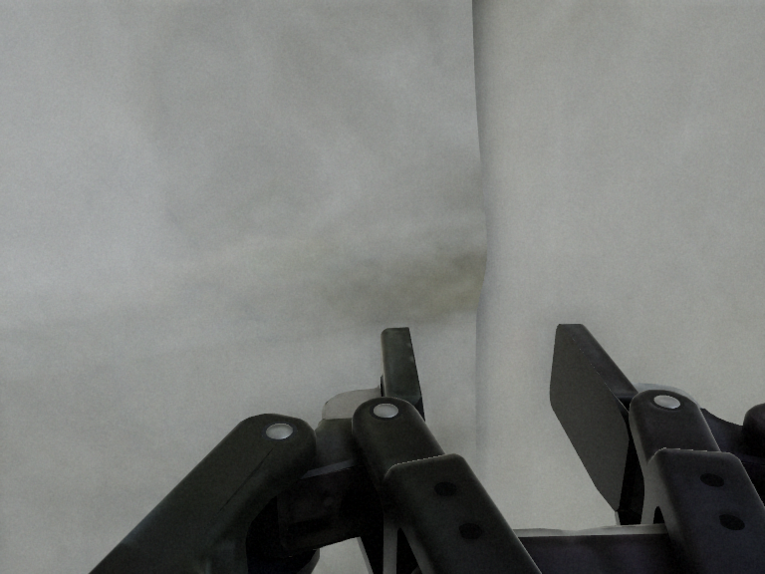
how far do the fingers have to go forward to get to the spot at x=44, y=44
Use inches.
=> About 1.1 inches
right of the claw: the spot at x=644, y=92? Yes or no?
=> Yes
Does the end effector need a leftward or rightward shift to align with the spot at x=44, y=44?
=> Left
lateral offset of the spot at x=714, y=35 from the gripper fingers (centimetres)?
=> Right 6.2 centimetres
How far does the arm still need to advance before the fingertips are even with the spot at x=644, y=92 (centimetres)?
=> About 2.9 centimetres
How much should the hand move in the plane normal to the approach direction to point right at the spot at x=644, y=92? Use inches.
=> Right 1.8 inches, up 2.4 inches
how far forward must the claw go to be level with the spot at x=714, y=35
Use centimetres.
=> About 2.9 centimetres
